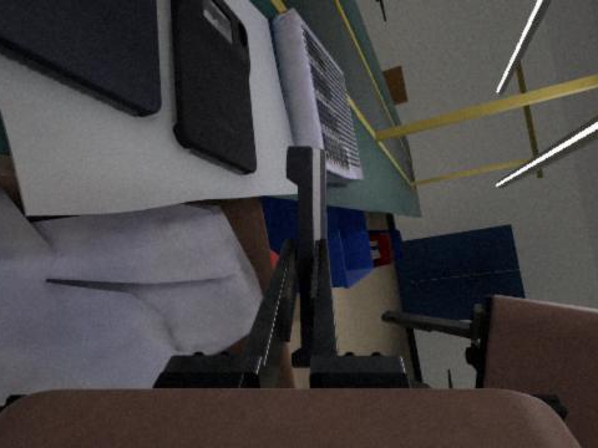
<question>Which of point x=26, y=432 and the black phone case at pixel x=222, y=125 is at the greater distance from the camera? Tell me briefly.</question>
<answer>the black phone case at pixel x=222, y=125</answer>
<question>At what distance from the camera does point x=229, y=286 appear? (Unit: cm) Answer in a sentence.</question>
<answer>That's 43.0 cm.</answer>
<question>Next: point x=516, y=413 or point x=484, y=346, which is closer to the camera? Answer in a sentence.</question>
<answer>Pretty sure it's point x=516, y=413.</answer>
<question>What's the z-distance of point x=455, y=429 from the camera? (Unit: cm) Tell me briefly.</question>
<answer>Approximately 6.8 cm.</answer>
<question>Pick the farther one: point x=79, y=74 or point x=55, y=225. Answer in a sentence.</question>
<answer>It would be point x=55, y=225.</answer>
